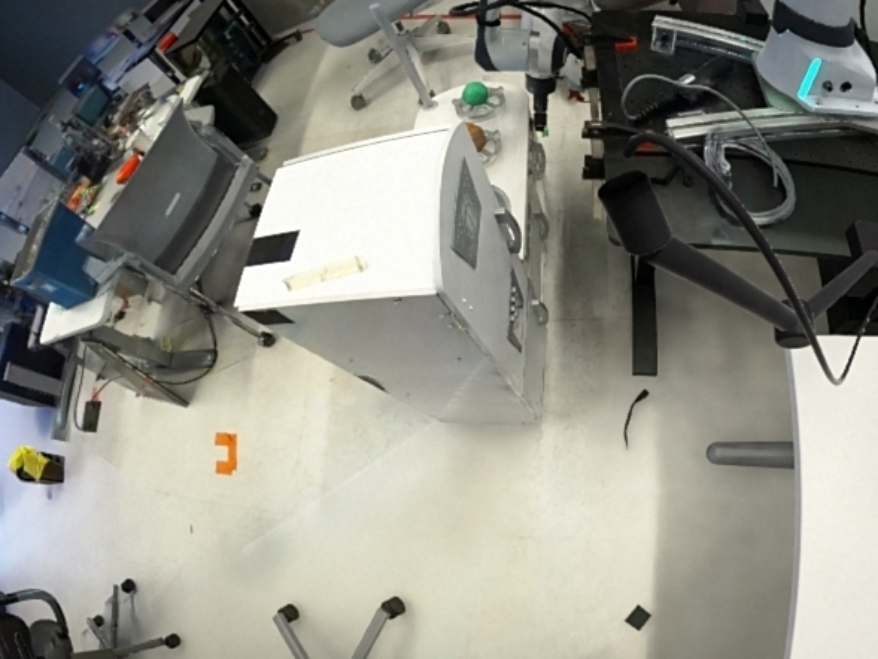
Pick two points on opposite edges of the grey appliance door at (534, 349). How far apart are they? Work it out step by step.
Actual size ~ 25.1 cm
Edges: (531, 412), (537, 299)
Size in the image = sqrt((537 - 531)**2 + (412 - 299)**2) = 113 px
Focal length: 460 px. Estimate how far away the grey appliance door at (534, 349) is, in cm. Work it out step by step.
Distance from the camera = focal length * actual size / size in the image = 460 * 25.1 / 113 = 102.2 cm
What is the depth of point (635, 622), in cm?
105.4
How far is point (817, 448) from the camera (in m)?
0.41
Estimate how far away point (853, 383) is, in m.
0.42
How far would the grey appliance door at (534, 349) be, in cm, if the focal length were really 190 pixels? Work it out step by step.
Distance from the camera = focal length * actual size / size in the image = 190 * 25.1 / 113 = 42.2 cm
